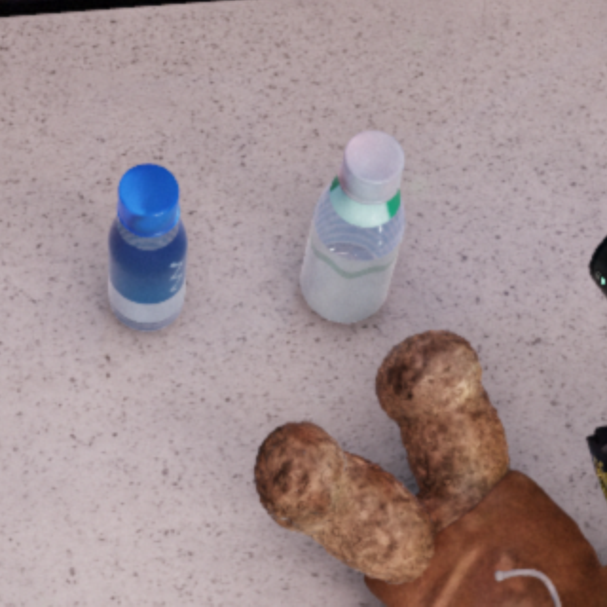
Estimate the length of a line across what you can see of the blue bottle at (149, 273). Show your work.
Actual size: about 4.7 cm
Endpoints: (108, 273), (185, 273)
Size in the image = 185 - 108 = 77 px
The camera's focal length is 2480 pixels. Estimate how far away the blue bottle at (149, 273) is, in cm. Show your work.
Depth = focal length * actual size / size in the image = 2480 * 4.7 / 77 = 151.4 cm
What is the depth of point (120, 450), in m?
1.520
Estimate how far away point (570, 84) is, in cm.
169.6
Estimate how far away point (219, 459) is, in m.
1.523
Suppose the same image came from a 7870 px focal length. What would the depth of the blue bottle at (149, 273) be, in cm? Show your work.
Depth = focal length * actual size / size in the image = 7870 * 4.7 / 77 = 480.4 cm
